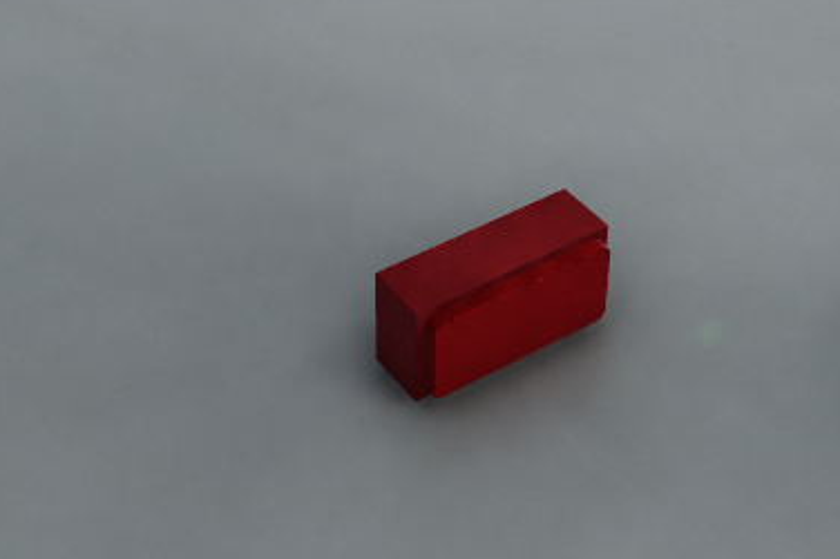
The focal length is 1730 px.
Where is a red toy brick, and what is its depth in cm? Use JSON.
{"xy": [438, 311], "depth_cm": 44.7}
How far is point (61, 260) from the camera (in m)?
0.513
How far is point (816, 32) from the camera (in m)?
0.608
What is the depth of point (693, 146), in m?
0.554
